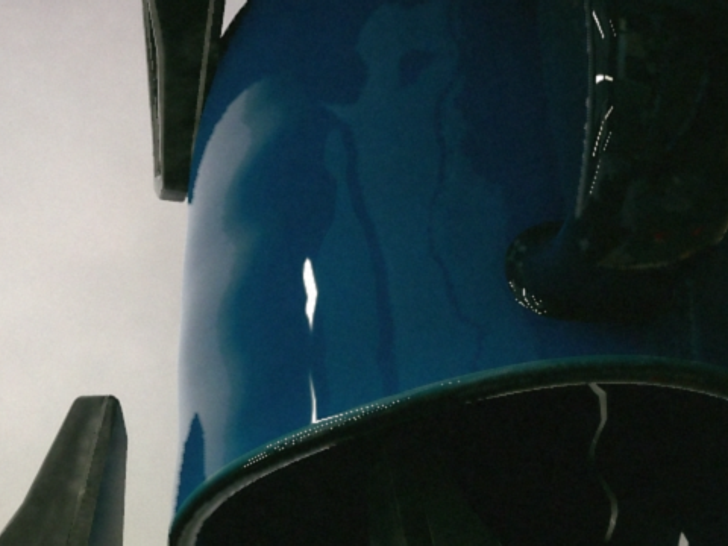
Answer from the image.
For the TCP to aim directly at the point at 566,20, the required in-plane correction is 4.0 cm to the right and 6.6 cm up.
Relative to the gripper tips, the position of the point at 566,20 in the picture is higher.
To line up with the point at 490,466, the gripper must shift right.
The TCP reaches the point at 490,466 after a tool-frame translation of 4.2 cm to the right, 1.7 cm down and 2.2 cm forward.
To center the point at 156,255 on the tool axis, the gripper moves 4.7 cm to the left and 17.5 cm down.
